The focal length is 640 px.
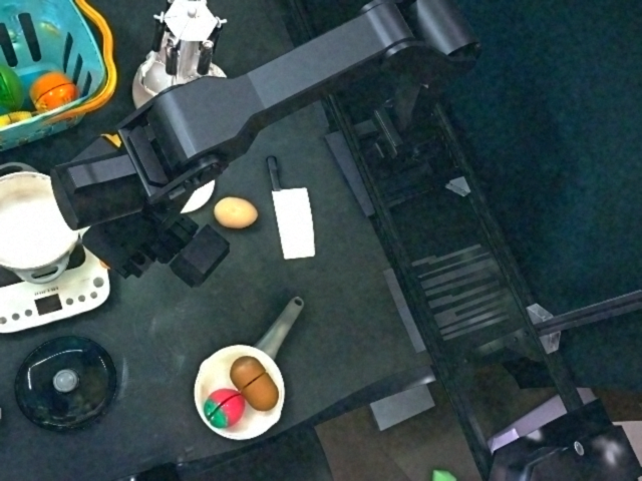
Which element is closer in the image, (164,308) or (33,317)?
(33,317)

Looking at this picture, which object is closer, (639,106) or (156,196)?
(156,196)

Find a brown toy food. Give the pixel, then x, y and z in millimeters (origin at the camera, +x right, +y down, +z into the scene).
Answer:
(258, 394), at (-78, 193, 795)

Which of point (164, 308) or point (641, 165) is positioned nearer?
point (641, 165)

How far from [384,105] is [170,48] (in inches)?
10.84

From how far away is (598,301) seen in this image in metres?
0.891

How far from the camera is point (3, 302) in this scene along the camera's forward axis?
0.756m

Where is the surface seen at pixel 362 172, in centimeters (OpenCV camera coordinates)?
(6.3, -10.2, 95.7)

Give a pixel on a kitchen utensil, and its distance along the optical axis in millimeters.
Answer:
(149, 77), 886 millimeters

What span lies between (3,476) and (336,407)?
16.18 inches

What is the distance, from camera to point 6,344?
0.775 meters

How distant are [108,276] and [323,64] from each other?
45.8 centimetres

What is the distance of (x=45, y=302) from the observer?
77.2cm

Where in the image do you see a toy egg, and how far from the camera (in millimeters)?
(226, 212), 859 millimeters

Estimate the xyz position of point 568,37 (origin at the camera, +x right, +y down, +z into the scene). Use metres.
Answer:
(0.332, -0.273, 0.854)

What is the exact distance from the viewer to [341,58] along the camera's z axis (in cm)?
52.2

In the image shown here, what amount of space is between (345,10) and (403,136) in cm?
36.5

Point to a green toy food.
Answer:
(16, 96)

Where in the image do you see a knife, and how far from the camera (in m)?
(298, 227), 0.918 m

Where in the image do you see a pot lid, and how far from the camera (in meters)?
(88, 380), 0.773 meters

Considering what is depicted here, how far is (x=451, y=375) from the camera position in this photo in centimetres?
90.6

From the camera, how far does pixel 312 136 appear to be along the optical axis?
974mm

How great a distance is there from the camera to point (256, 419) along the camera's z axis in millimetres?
823
